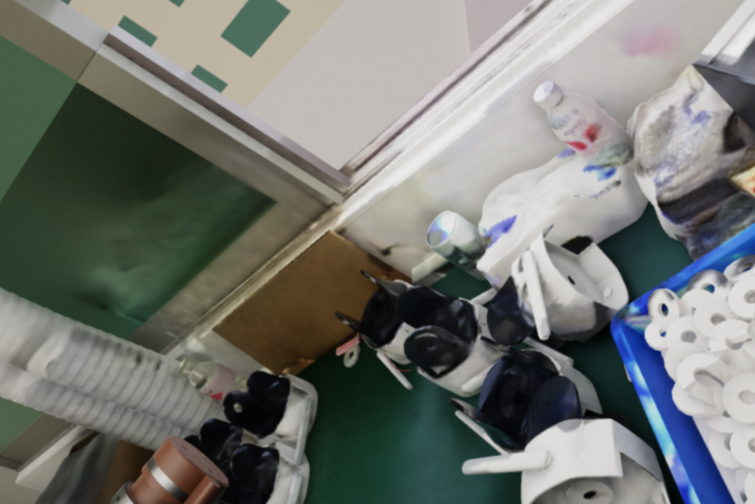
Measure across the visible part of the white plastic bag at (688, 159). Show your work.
Physical size ≈ 15.5 cm
Edges: (638, 106), (728, 201)
Size in the image = √((728 − 638)² + (201 − 106)²) = 131 px
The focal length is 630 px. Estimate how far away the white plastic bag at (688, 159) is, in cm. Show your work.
Distance = focal length × physical size / size in the image = 630 × 15.5 / 131 = 74.5 cm
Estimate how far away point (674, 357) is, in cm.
57.6
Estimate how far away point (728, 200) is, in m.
0.685
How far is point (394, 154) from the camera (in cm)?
97.9
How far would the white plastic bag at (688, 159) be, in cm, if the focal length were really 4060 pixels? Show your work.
Distance = focal length × physical size / size in the image = 4060 × 15.5 / 131 = 480.4 cm
